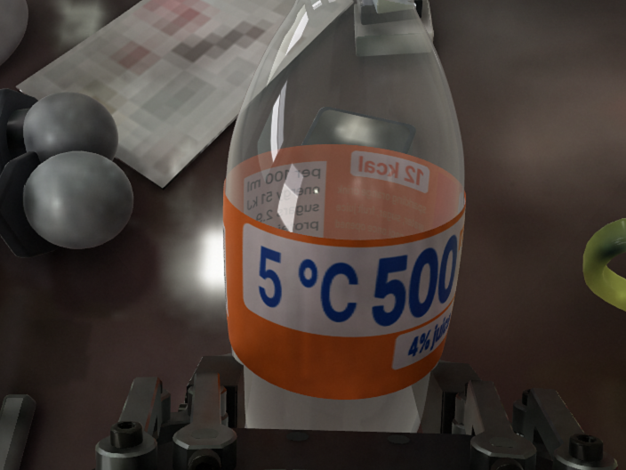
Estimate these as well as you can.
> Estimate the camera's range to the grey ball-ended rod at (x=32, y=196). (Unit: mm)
359mm.
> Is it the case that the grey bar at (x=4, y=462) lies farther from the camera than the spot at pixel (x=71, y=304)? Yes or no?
No
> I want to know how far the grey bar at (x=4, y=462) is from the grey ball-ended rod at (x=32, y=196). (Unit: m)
It's about 0.132m.
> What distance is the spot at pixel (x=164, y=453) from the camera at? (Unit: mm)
Depth: 126mm.
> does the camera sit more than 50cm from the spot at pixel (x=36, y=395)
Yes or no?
No
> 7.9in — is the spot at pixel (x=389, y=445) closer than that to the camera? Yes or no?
Yes
